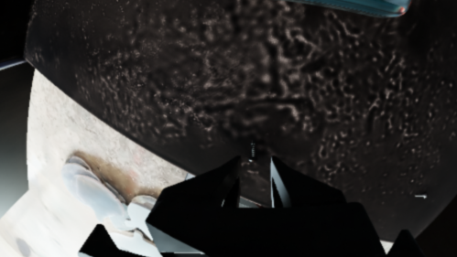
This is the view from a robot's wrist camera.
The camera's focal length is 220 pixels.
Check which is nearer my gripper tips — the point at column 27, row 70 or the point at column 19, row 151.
The point at column 27, row 70
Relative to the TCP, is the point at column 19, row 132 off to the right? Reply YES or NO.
NO
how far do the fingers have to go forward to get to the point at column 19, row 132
1.4 cm
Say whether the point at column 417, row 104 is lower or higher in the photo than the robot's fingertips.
Higher
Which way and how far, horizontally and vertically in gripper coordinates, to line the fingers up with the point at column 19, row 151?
Left: 32.2 cm / down: 3.3 cm
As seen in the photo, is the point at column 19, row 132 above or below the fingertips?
Above
